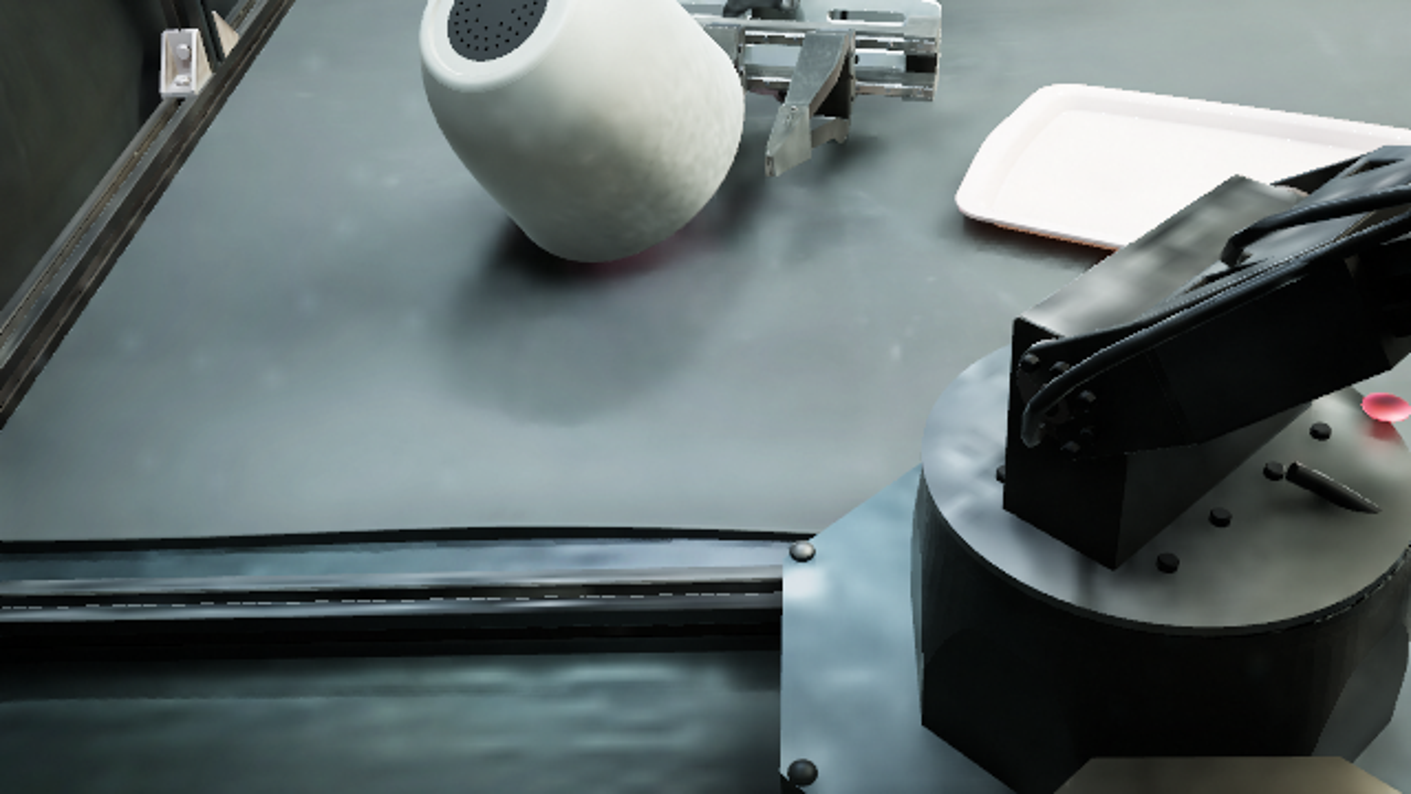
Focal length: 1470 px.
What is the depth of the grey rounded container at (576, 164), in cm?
64.2
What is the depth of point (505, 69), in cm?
57.7
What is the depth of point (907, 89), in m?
0.715
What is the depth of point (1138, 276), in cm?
34.2
